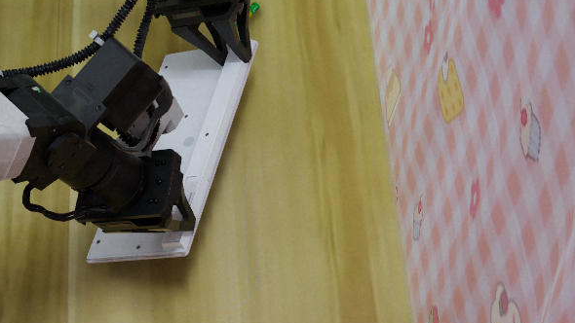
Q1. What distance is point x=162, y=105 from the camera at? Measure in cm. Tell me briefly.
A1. 109 cm, roughly.

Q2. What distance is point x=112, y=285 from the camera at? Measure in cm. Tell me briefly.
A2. 128 cm, roughly.

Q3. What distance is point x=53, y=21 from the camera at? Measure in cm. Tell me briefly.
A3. 147 cm, roughly.

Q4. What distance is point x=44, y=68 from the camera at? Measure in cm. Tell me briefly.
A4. 106 cm, roughly.

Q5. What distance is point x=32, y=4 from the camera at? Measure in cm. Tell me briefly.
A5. 148 cm, roughly.

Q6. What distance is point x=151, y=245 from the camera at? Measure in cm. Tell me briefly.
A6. 123 cm, roughly.

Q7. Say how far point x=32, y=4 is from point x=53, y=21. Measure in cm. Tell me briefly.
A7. About 4 cm, straight-line.

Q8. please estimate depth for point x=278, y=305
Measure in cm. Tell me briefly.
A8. It's 128 cm away.

